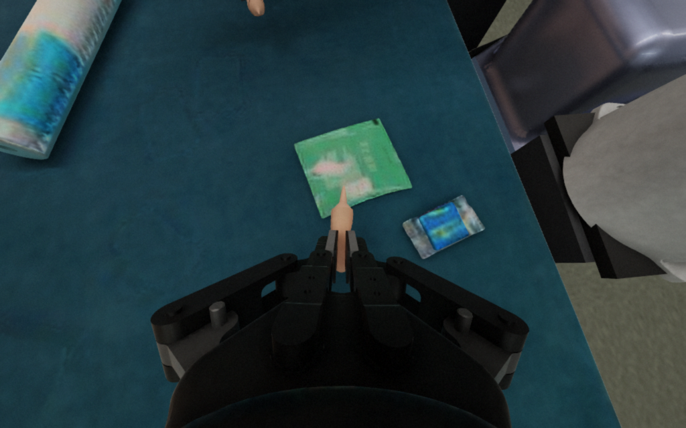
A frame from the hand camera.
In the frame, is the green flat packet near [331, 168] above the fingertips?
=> yes
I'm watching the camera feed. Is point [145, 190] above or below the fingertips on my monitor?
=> above
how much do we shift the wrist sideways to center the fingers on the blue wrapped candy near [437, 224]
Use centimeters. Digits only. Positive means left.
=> -9.0
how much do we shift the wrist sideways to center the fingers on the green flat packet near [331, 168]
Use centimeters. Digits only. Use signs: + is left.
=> +1.1
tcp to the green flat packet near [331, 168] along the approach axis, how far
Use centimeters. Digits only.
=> 7.8
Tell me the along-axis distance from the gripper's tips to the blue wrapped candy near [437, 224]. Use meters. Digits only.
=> 0.044
